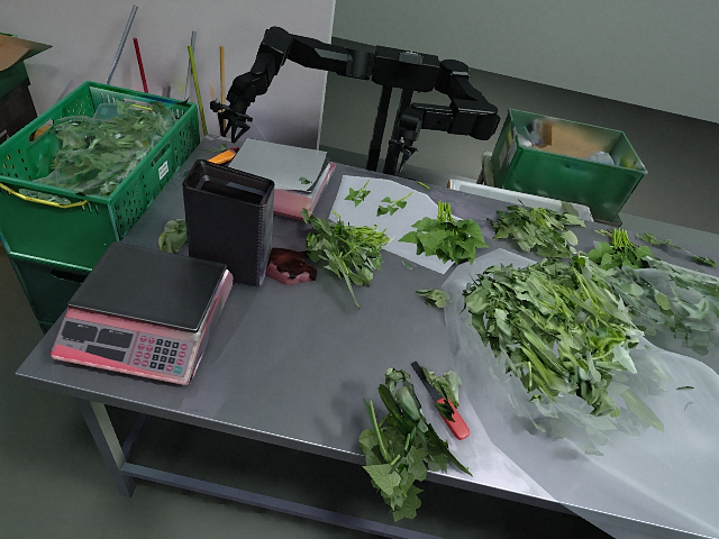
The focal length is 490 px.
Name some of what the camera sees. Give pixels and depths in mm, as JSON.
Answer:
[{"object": "green bin", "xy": [557, 177], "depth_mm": 2326}]

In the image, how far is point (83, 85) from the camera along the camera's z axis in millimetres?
1691

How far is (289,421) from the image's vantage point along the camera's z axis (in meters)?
1.075

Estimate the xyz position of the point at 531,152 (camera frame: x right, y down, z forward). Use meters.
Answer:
(0.791, -0.538, 2.251)

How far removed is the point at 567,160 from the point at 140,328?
77.24 inches

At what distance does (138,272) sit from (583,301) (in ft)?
3.763

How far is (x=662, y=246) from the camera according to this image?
1.786m

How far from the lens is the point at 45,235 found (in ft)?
4.731

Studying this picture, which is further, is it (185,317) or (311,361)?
(311,361)

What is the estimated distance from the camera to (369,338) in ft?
4.176

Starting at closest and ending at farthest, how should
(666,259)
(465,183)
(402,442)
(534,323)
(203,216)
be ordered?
(402,442) < (203,216) < (534,323) < (666,259) < (465,183)

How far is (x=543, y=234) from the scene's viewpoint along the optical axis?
5.361 ft

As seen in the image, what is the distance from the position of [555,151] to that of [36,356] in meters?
2.433

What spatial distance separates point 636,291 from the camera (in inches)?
58.12

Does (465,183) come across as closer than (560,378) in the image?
No

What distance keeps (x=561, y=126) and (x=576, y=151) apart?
160mm

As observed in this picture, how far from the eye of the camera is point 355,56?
1.952 meters

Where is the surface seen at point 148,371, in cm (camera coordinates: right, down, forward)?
(-45.5, 22.0, 106.0)
